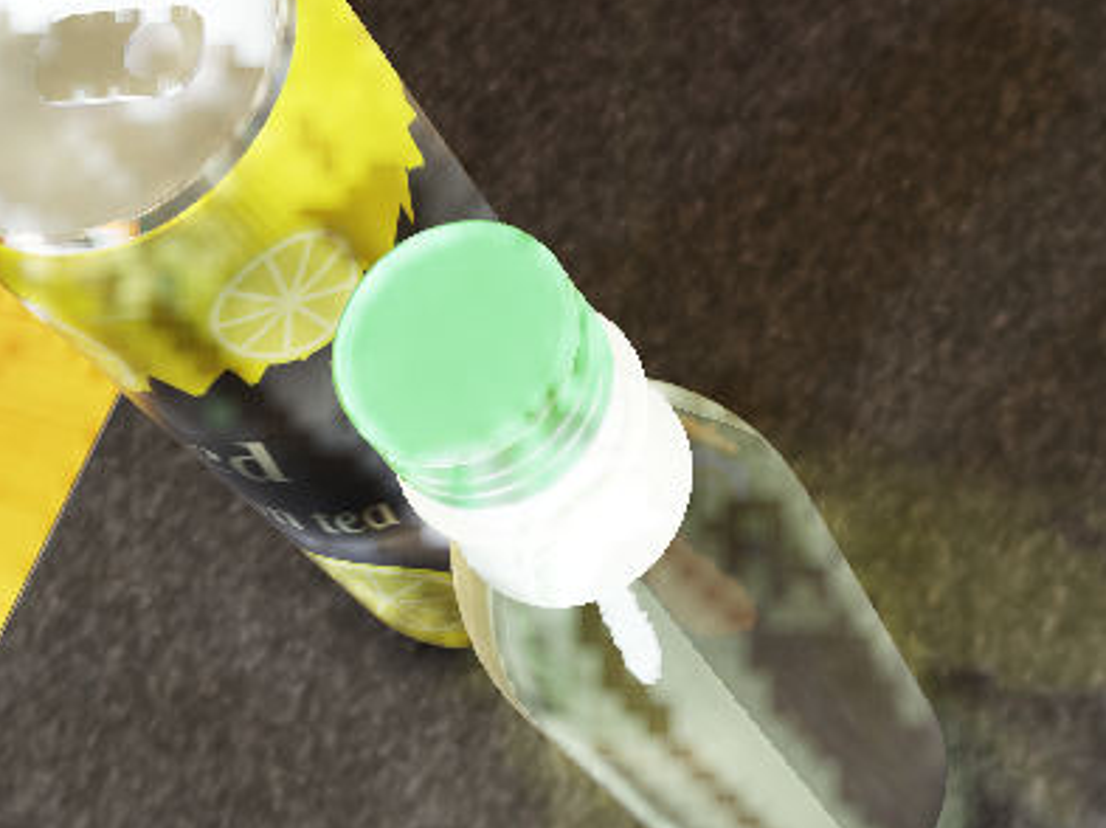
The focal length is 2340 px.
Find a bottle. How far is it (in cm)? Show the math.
Pixel: (460, 316)
Edge pixels: (382, 259), (571, 475)
Size in the image = √((571 - 382)² + (475 - 259)²) = 287 px
Actual size ≈ 3.0 cm
Distance from the camera = focal length · actual size / size in the image = 2340 · 3.0 / 287 = 24.5 cm
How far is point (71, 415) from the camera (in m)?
1.401
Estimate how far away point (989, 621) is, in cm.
39.1
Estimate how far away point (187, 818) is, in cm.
42.7
